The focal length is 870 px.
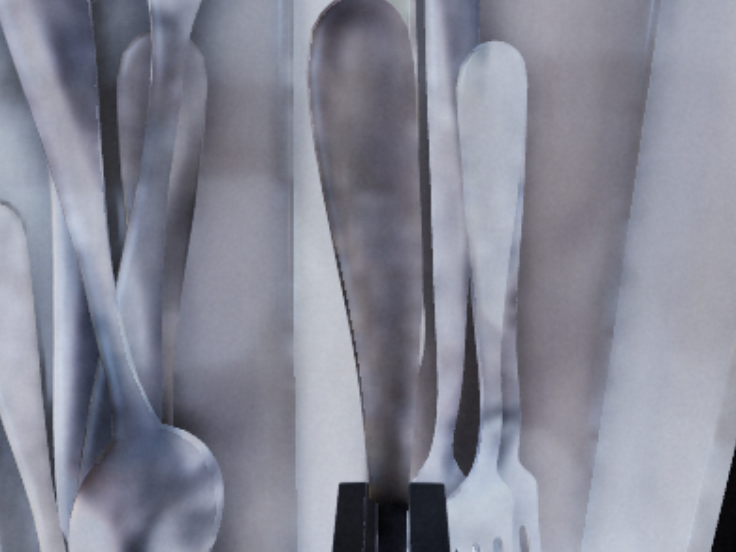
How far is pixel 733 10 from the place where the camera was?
0.198 metres

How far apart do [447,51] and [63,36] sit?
0.083m

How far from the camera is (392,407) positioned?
0.146 meters

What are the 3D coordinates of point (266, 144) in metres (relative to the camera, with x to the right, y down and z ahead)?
(-0.023, -0.030, 0.201)

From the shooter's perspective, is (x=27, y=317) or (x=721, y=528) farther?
(x=721, y=528)

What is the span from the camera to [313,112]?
0.437ft

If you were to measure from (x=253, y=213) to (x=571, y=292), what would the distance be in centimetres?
9.3

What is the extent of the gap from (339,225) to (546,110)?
0.337 feet

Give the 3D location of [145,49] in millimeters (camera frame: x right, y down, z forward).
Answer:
(-46, -46, 181)

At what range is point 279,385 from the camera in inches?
8.78

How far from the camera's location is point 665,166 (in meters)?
0.223

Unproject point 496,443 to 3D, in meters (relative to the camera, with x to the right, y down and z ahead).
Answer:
(0.035, 0.046, 0.235)

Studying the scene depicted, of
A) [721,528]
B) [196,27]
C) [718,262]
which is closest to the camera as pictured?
[196,27]

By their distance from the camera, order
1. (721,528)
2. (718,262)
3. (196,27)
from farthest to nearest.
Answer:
1. (721,528)
2. (718,262)
3. (196,27)

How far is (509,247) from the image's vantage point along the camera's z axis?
0.724 feet

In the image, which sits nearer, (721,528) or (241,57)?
(241,57)

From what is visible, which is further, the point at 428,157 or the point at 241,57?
the point at 428,157

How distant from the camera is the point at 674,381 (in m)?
0.229

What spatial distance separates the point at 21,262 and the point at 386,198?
0.309 ft

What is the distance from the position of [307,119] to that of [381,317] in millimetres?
68

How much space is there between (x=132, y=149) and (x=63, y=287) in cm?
3.4

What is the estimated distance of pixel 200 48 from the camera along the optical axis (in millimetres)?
190

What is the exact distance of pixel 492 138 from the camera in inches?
8.30
